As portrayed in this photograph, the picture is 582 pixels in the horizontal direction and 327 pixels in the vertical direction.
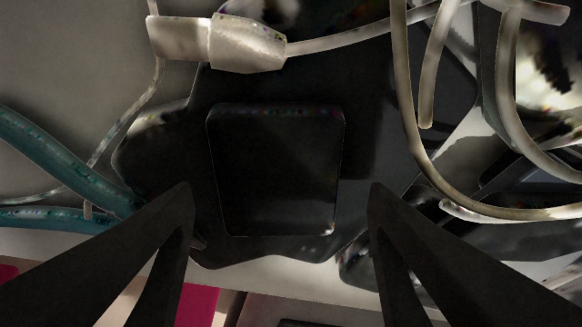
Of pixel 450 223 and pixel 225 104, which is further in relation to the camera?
pixel 450 223

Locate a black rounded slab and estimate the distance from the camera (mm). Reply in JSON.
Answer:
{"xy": [269, 166], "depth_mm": 113}

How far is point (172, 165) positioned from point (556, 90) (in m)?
0.124

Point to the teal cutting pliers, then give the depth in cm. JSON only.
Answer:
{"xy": [74, 171], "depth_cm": 12.2}

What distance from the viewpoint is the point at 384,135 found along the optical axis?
11.7cm

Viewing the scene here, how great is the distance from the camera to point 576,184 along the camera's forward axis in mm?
121

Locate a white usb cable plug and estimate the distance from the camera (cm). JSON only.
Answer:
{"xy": [235, 37], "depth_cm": 8.9}

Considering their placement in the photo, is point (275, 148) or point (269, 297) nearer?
point (275, 148)

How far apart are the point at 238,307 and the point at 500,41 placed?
587 mm

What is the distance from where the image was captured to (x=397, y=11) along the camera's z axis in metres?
0.072

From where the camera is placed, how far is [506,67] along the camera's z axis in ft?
0.231

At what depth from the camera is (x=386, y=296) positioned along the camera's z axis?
0.099m

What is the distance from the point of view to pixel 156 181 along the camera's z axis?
0.128 meters

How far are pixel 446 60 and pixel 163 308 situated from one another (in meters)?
0.109

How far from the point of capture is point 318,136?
0.106 metres

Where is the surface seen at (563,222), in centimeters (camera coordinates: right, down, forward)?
(9.5, 2.0, 11.8)

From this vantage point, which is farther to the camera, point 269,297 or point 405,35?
point 269,297

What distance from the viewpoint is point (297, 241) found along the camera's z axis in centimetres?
14.9

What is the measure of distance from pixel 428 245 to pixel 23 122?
133 millimetres

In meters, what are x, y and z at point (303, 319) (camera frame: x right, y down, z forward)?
(0.015, 0.195, 0.425)
